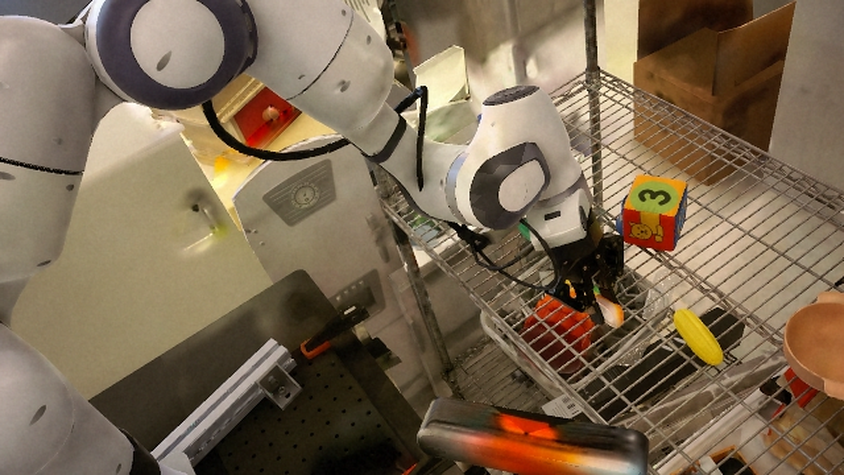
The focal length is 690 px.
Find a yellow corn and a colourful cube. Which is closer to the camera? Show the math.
Yellow corn: at (695, 342), depth ≈ 89.9 cm
Colourful cube: at (663, 199), depth ≈ 101.1 cm
Comparison: 89.9 < 101.1
Closer: yellow corn
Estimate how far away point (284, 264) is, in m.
1.302
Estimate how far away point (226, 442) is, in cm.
92.8
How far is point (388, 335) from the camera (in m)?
1.575
